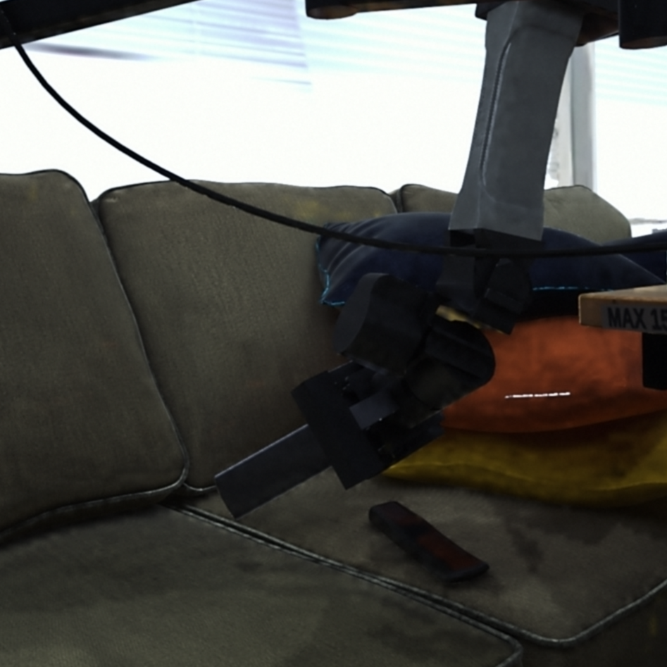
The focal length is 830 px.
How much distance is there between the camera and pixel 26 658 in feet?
2.247

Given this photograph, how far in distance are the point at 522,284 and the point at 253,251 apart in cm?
69.0

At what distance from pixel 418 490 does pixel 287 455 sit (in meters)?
0.300

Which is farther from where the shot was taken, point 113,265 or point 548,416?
point 113,265

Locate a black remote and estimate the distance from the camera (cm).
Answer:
(422, 533), 89.2 cm

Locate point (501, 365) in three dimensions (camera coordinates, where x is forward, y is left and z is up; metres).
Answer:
(1.024, -0.208, -0.040)

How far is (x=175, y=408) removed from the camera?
1.121 metres

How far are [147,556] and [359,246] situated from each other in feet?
1.645

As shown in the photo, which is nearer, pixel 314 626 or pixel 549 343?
pixel 314 626

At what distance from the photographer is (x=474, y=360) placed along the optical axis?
641mm

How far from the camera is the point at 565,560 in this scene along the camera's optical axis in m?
0.843

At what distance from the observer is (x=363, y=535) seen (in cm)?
94.1

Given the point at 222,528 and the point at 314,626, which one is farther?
the point at 222,528

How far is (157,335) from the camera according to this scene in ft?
3.747

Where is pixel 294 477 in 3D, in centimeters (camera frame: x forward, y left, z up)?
(82.9, 3.9, -14.5)

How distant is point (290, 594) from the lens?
78.8cm

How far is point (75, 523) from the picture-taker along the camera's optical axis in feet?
3.331

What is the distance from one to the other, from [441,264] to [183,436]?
1.351 feet
